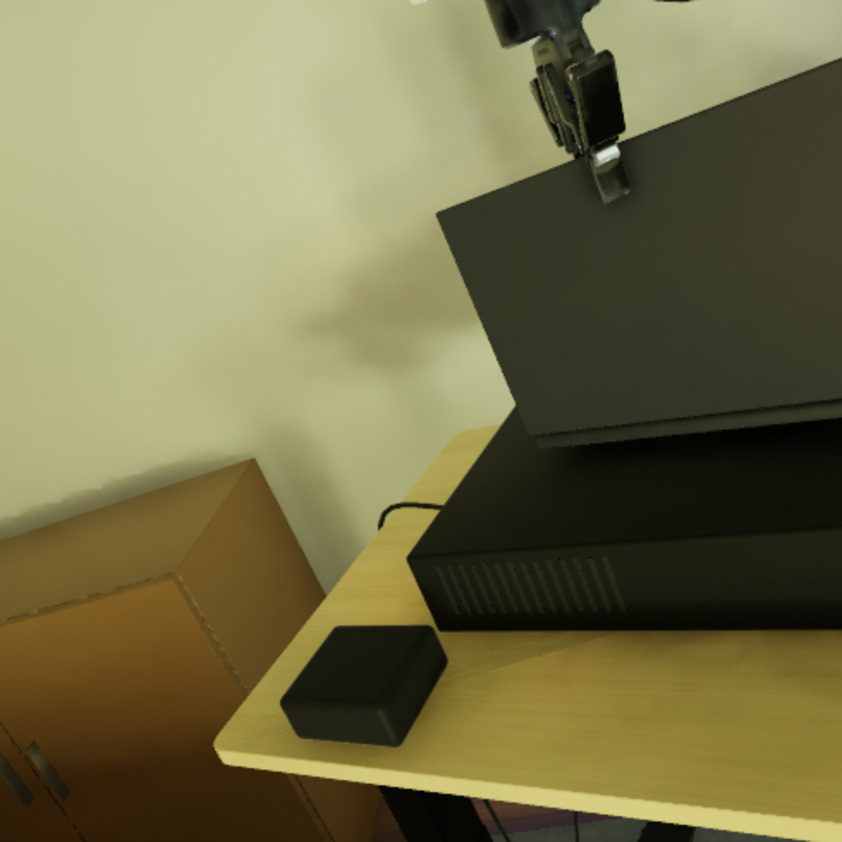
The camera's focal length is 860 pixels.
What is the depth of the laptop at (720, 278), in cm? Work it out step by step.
Physical span ≈ 24.5 cm
Endpoints: (662, 125), (776, 424)
Apparent span = √((776 − 662)² + (424 − 125)²) = 320 px
Depth = focal length × physical span ÷ apparent span = 860 × 24.5 ÷ 320 = 65.8 cm
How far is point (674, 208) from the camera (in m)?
0.625
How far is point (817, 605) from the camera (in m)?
0.618
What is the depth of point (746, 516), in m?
0.636
